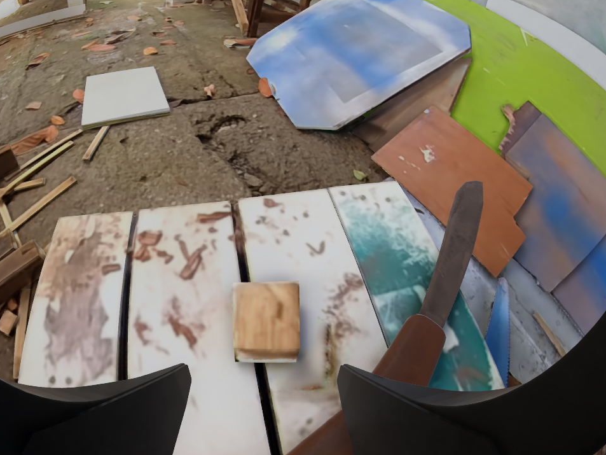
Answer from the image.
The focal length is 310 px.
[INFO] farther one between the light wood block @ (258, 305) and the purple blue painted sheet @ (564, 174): the purple blue painted sheet
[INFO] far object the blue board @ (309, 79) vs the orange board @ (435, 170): the blue board
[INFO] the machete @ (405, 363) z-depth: 16.0 centimeters
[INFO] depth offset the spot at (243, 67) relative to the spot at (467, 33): 32.5 centimeters
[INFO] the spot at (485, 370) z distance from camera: 18.5 centimeters
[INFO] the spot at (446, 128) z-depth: 83.2 centimeters
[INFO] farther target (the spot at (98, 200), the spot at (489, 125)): the spot at (489, 125)
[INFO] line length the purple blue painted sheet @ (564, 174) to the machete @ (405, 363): 89.5 centimeters
